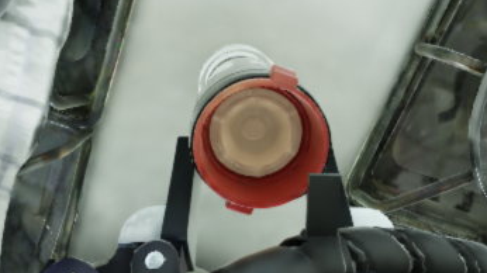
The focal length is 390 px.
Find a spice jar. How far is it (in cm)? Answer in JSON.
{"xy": [258, 118], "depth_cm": 12.9}
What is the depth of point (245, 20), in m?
0.235
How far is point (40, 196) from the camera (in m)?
0.295
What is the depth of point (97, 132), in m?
0.257
